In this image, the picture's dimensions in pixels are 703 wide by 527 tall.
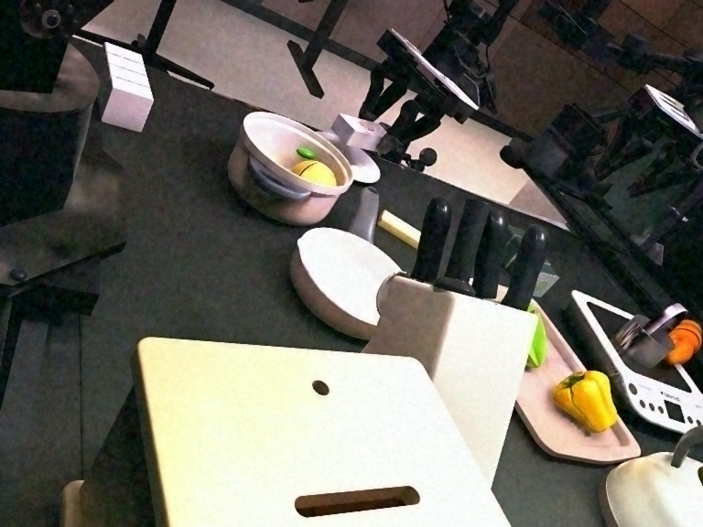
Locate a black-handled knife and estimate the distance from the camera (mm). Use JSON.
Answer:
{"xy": [431, 246], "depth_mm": 380}

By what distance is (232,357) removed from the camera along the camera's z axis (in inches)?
9.97

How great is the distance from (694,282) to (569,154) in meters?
0.314

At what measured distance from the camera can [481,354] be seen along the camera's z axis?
0.358 m

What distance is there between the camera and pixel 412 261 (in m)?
0.660

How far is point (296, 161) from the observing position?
2.117ft

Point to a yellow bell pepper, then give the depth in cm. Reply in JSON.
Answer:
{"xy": [570, 395], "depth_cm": 56.2}

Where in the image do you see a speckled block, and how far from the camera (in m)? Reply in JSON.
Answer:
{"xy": [356, 130], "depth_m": 0.703}

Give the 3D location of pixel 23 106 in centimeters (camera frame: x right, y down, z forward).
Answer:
(-16.4, -7.8, 30.8)

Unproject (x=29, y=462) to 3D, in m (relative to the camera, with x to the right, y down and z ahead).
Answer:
(-0.153, 0.095, 0.293)

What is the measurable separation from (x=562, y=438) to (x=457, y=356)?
0.837 ft

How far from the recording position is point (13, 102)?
307 mm

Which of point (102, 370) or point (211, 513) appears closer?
point (211, 513)

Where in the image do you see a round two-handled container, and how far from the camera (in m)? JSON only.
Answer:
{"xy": [272, 181], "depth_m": 0.534}

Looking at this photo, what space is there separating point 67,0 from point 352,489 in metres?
0.257

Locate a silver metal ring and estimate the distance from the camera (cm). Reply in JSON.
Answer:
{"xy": [647, 348], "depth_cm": 67.0}

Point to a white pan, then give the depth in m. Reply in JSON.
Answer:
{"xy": [320, 263], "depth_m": 0.554}

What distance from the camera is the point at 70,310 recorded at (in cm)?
35.1

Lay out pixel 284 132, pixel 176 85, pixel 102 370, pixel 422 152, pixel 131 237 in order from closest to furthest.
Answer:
pixel 102 370, pixel 131 237, pixel 284 132, pixel 176 85, pixel 422 152

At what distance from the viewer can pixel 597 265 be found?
990mm

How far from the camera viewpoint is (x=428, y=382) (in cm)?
31.1

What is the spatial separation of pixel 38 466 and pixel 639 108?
67.0 centimetres

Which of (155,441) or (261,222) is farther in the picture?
(261,222)
